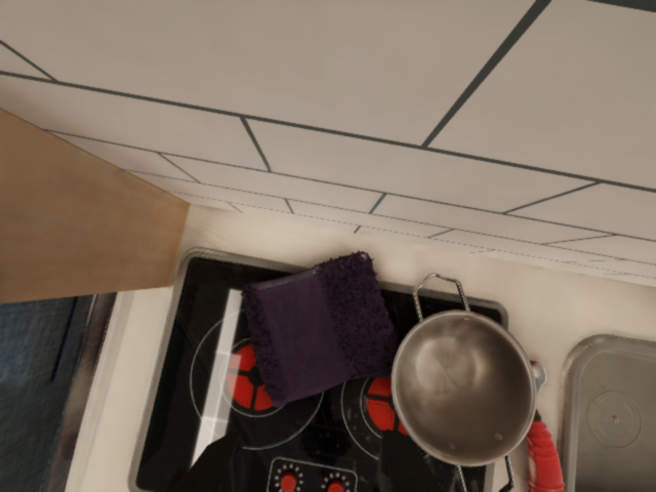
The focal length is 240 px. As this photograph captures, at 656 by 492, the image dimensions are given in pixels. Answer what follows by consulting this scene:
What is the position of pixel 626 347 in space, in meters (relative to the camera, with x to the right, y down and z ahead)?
(0.246, 0.084, 0.201)

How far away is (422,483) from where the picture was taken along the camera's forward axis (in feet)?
0.236

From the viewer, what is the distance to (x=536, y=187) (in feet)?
0.246

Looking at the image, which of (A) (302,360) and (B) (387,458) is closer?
(B) (387,458)

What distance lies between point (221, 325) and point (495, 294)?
0.231 metres

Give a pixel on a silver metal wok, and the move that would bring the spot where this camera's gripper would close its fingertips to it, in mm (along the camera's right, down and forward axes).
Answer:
(475,398), offset (122, 41, 99)

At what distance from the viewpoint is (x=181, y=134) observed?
83 mm

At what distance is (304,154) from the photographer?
8.1 centimetres

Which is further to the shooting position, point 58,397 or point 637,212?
point 58,397

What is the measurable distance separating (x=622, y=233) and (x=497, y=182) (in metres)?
0.073

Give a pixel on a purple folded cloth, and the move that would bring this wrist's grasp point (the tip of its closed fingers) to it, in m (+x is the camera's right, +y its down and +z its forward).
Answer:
(300,325), offset (-0.014, -0.020, 0.087)

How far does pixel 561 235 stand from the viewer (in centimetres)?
11.7

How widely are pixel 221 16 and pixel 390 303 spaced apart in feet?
0.645

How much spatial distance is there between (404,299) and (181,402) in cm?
19.6

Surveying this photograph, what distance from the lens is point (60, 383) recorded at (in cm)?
25.4

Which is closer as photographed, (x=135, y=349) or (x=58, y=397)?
(x=135, y=349)

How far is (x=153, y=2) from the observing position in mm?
39

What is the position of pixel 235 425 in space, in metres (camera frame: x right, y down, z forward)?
(-0.073, 0.141, 0.191)

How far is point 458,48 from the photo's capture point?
3.7cm
